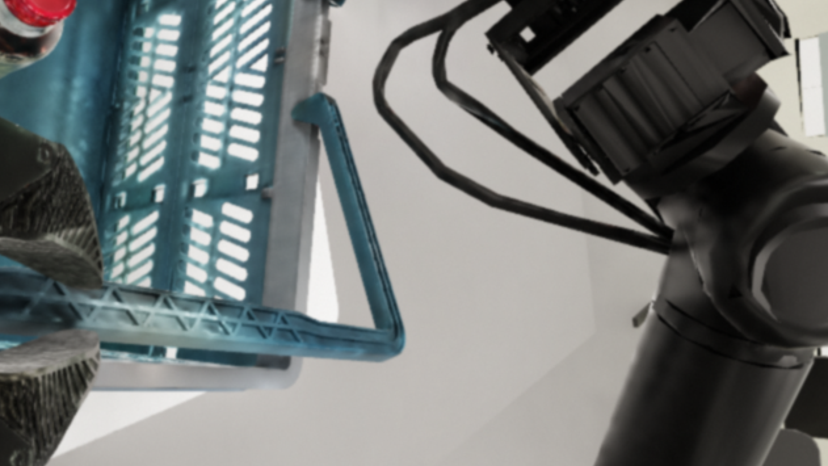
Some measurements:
(1) The surface at (240, 362): how far in front of the fingers, along the direction the hand points in mm? Digits only.
Solution: 218
